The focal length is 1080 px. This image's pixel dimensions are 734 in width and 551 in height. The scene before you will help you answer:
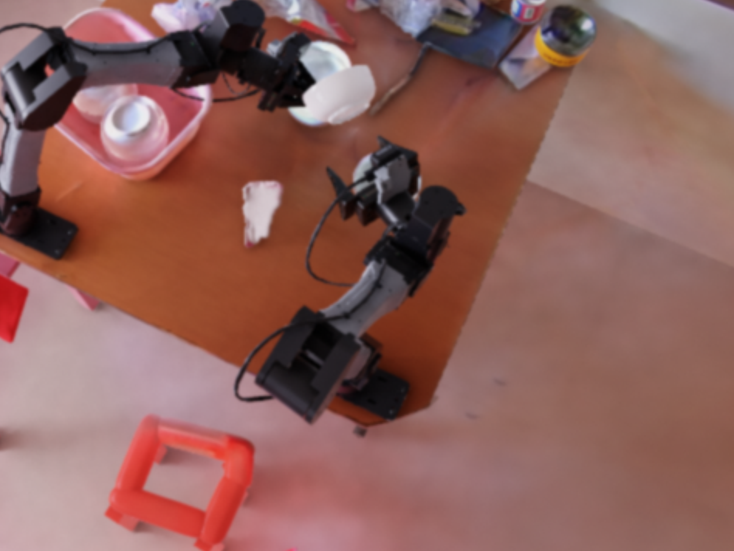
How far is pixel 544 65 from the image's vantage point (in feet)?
6.38

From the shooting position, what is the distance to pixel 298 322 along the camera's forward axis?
1.35 metres

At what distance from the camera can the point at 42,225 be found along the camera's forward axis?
5.921 feet

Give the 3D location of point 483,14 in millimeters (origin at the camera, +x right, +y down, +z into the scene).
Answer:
(213, -474, 1955)

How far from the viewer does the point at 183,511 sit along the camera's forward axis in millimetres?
2204

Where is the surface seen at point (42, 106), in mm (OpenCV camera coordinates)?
(-451, -235, 1459)

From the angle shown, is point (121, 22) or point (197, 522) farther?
point (197, 522)

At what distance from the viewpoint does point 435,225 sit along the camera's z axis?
1.49 meters

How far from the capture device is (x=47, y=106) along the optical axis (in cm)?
146.5

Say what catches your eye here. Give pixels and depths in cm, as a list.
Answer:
- red footstool (220, 514): 220.3 cm
- white bowl (333, 102): 162.4 cm

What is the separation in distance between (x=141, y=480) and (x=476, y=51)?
1100 millimetres

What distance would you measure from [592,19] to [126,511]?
1.33 meters

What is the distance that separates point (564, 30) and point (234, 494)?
3.678 ft

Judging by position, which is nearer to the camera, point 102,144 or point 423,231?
point 423,231

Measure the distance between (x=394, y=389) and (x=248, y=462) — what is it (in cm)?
62.0

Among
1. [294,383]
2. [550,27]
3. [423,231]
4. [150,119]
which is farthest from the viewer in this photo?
[550,27]

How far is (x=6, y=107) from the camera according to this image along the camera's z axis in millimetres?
1528

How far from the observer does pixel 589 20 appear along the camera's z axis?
192.6 cm
